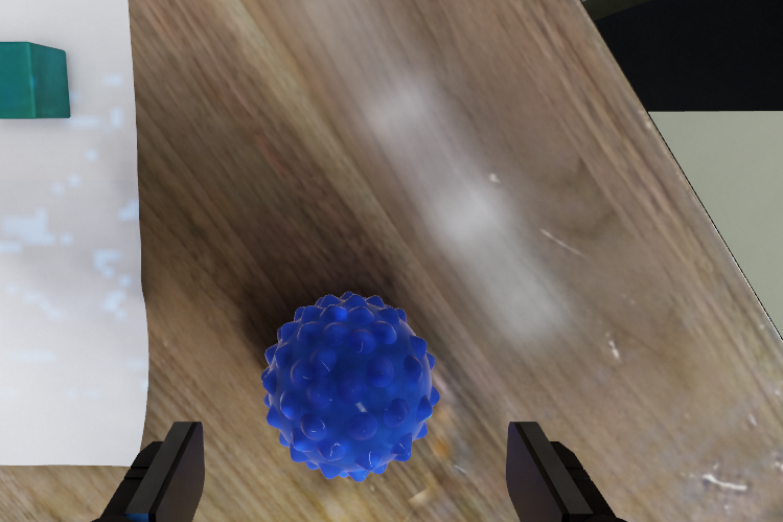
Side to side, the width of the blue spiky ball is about 2.3 inches.
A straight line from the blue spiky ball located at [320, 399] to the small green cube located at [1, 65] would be 6.1 inches long.
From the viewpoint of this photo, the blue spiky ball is 6.6 inches away.
